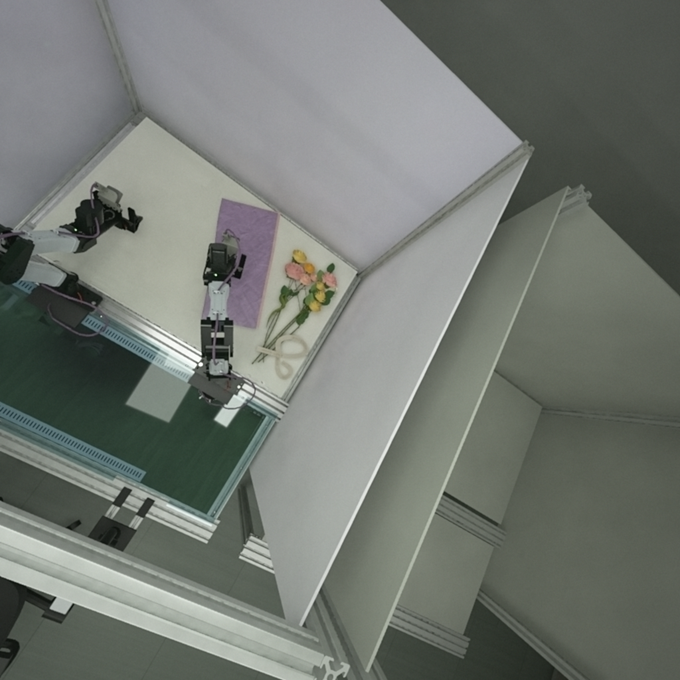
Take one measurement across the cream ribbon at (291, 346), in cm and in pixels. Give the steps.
Physical span ≈ 15.6 cm
Edge pixels: (274, 361), (302, 338)
Span in the image = √((302 − 274)² + (361 − 338)²) = 36 px
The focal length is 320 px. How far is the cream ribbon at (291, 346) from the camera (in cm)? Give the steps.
Distance = focal length × physical span ÷ span in the image = 320 × 15.6 ÷ 36 = 138.7 cm
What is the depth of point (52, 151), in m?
1.17
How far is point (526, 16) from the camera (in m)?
1.37
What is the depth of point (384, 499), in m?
0.69
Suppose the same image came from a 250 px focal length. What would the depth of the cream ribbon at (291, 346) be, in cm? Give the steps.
Distance = focal length × physical span ÷ span in the image = 250 × 15.6 ÷ 36 = 108.3 cm
